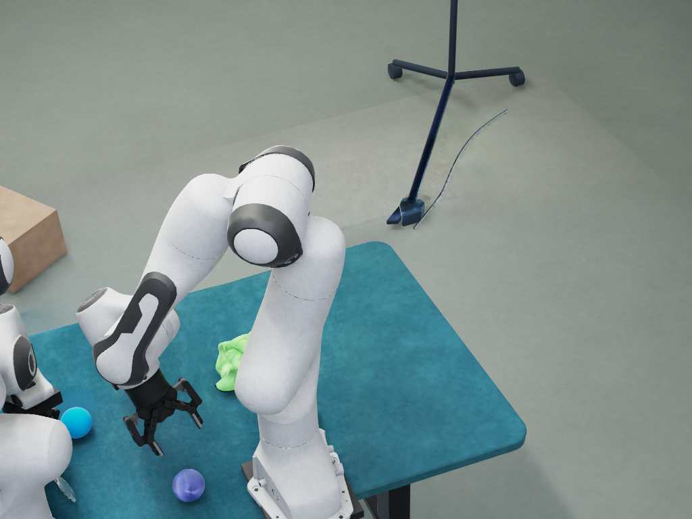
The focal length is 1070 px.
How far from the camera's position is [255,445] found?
215.7cm

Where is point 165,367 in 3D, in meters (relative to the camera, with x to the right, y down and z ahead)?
(-0.393, 0.236, 2.332)

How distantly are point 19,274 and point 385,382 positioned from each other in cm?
181.2

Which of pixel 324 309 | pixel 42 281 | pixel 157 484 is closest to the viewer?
pixel 324 309

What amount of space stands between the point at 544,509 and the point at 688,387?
657 mm

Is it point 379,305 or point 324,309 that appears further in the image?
point 379,305

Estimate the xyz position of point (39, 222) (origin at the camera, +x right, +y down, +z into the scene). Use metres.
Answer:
(-1.037, -0.125, 3.629)

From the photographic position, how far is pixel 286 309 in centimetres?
171.7

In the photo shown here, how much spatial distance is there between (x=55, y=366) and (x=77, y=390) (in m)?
0.096

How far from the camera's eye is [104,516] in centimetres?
203.3

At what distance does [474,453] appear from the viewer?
6.966 feet

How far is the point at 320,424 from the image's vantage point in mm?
2195

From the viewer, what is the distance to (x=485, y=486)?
295.4 centimetres

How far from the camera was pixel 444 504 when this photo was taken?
291.1cm

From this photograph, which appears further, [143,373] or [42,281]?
[42,281]

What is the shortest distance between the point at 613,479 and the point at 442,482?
473mm

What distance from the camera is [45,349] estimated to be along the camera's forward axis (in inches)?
94.00
